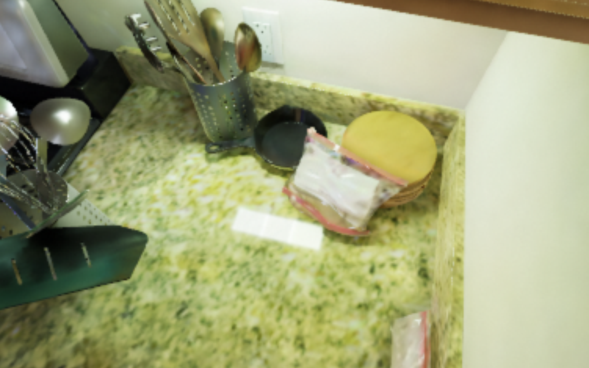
[request] Checking: how far is the slotted spatula seen at x=193, y=39 from my camera right now (cm)? Digits only.
[reply] 64.0
[request] Checking: how far is the plastic zip bag seen at x=417, y=349 from my camera right now (cm)? Digits only.
[reply] 50.8
[request] Checking: how far is the small black skillet seen at x=282, y=146 from my camera right now (cm)? Digits only.
[reply] 75.5
[request] Checking: how far is the point at x=362, y=71 from my camera right now (cm)? Digits only.
[reply] 66.3
[request] Checking: how far is the food bag seen at x=346, y=207 from my camera right now (cm)? Digits only.
[reply] 60.9
[request] Checking: how far is the yellow-tan round disc seen at x=386, y=147 from my camera right now (cm)? Digits only.
[reply] 65.1
[request] Estimate depth: the point at x=531, y=285. Give it in cm. Digits only.
[reply] 32.4
